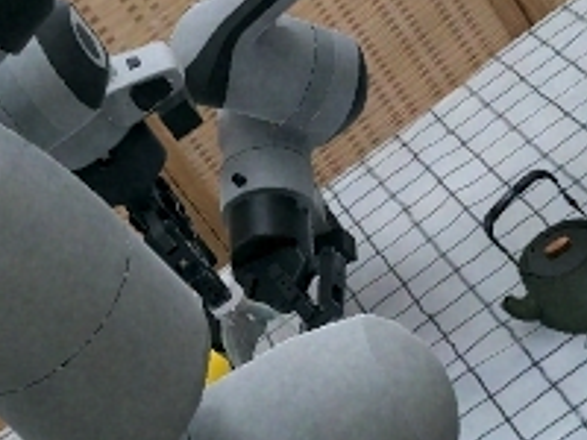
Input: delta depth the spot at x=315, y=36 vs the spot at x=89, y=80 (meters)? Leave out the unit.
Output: 0.33
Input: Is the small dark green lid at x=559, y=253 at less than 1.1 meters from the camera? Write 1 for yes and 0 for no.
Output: 0
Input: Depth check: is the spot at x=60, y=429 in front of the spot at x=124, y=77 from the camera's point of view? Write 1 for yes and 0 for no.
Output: 1
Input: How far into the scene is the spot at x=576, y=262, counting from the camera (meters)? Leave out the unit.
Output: 1.40
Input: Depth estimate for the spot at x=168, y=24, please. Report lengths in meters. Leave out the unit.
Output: 2.01
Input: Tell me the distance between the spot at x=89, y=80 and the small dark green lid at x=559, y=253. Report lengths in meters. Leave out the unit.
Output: 0.48
